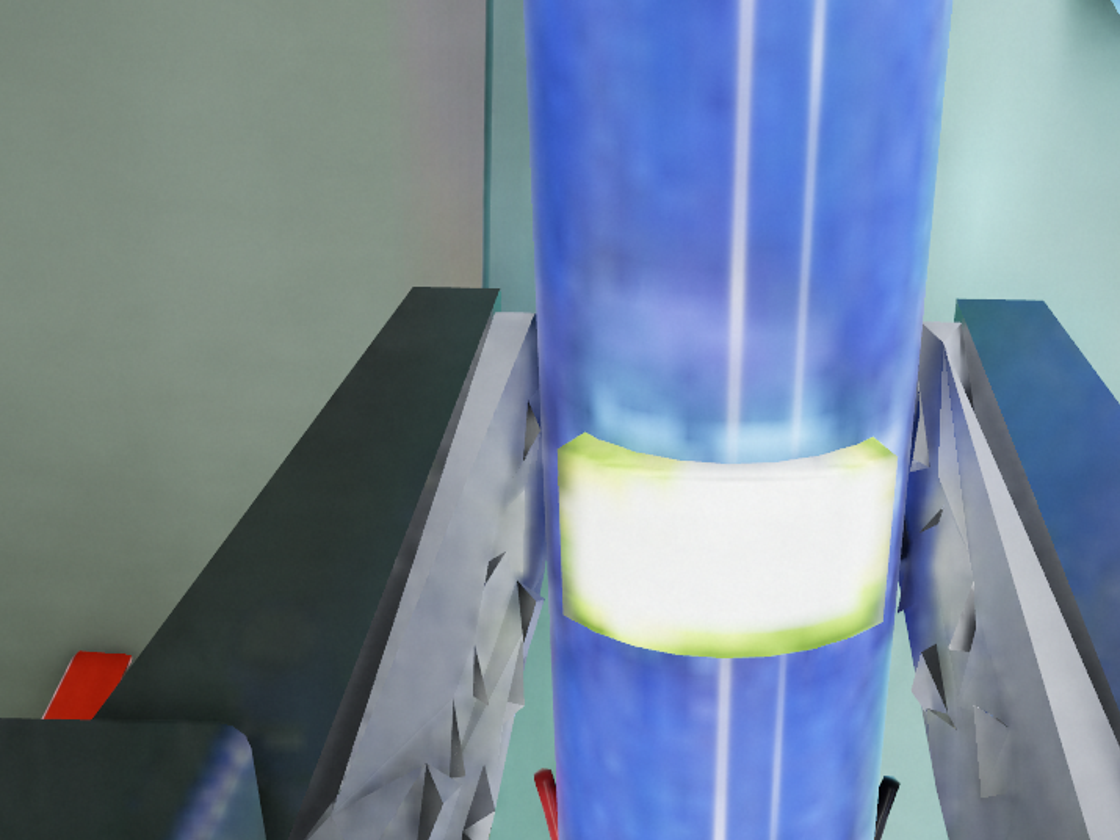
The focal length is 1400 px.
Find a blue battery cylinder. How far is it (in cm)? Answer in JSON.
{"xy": [735, 320], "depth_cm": 5.5}
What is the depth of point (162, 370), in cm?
94.7
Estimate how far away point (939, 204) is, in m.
0.11
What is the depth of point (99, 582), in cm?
102.0
